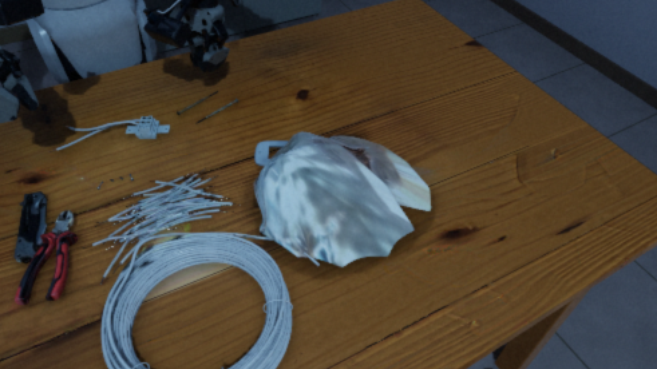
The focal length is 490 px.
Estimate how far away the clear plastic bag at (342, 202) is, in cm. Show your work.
Physical size ≈ 24.3 cm
Edge pixels: (272, 156), (398, 240)
Apparent size = √((398 − 272)² + (240 − 156)²) = 151 px
Distance = focal length × physical size / apparent size = 490 × 24.3 / 151 = 78.9 cm
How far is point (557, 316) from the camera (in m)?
1.118
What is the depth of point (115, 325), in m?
0.633
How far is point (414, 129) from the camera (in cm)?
98.3
